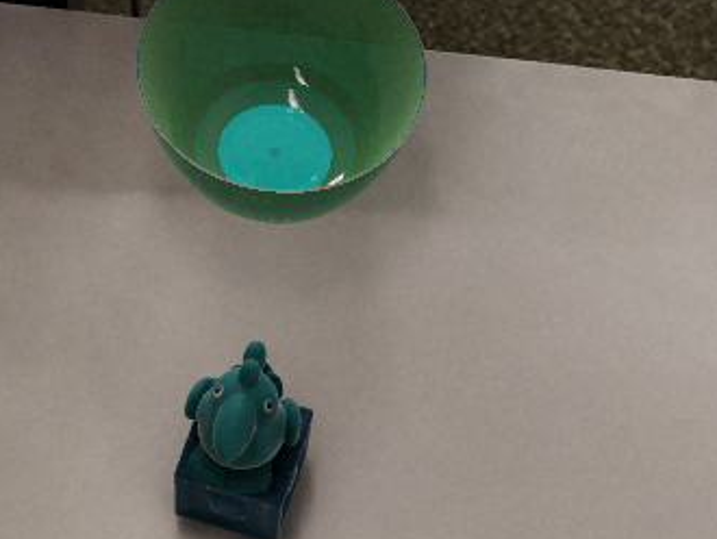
What's the camera's distance to the blue block at pixel <233, 507>? Answer in a sentence. The blue block at pixel <233, 507> appears at a camera distance of 36.6 inches.
Measure how far the green bowl at pixel <311, 127> and the blue block at pixel <233, 507> are from each other. Answer in a sentence. The Euclidean distance from the green bowl at pixel <311, 127> to the blue block at pixel <233, 507> measures 9.7 inches.
Distance of the teal toy at pixel <255, 405> relative to point <650, 507>? Answer in a sentence. The estimated distance from the teal toy at pixel <255, 405> to point <650, 507> is 9.2 inches.
Would you say the teal toy at pixel <255, 405> is behind point <626, 187>, depth-wise, from the camera's view? (yes/no) no
From where this photo was taken, how far away is point <650, 507>? Answer in a sentence. The estimated depth of point <650, 507> from the camera is 38.7 inches.
How far back from the lens is point <537, 474>? Answer in a sentence. Seen from the camera, point <537, 474> lies at a depth of 38.9 inches.
How far back from the lens is point <613, 474>? Answer in a sentence. Point <613, 474> appears at a camera distance of 39.0 inches.
